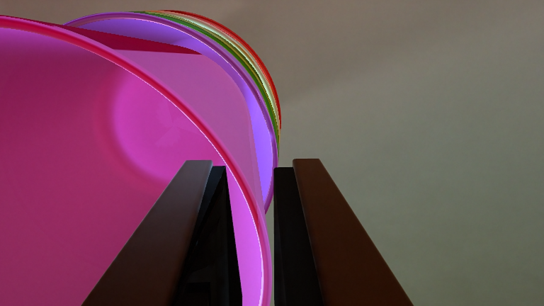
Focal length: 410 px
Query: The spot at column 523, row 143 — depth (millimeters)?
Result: about 232 mm
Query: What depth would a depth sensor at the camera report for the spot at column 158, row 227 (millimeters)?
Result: about 44 mm
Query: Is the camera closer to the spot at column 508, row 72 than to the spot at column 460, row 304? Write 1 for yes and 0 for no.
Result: 1
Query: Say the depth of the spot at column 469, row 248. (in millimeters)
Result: about 256 mm
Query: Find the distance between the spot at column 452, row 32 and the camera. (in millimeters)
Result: about 213 mm
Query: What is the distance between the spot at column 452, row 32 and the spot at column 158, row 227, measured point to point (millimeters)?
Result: about 212 mm
